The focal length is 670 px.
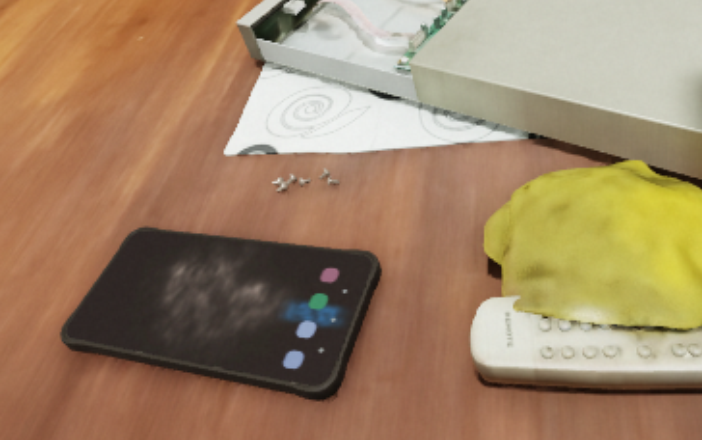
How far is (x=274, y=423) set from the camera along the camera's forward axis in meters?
0.331

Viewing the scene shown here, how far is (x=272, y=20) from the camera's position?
53.1 cm

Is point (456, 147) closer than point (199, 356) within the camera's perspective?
No

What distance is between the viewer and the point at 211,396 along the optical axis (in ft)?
1.150

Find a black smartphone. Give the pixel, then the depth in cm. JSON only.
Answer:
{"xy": [240, 288], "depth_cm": 37.8}

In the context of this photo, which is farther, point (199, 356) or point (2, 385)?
point (2, 385)

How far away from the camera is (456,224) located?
38.0 centimetres

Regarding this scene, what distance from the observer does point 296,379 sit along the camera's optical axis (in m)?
0.331

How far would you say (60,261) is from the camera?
449 millimetres

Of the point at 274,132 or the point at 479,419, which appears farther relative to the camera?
the point at 274,132

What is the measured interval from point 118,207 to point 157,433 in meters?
0.180

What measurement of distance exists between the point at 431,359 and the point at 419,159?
0.141 meters

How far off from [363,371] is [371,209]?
0.106 metres

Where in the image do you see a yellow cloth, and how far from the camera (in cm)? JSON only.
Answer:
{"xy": [564, 249], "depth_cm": 30.6}

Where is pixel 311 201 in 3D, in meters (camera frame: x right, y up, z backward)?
(-0.024, 0.013, -0.424)

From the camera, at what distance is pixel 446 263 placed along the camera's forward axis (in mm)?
364

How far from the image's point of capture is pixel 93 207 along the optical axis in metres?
0.478

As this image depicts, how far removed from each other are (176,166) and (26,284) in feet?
0.393

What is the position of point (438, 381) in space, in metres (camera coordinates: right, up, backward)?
(0.042, -0.073, -0.322)
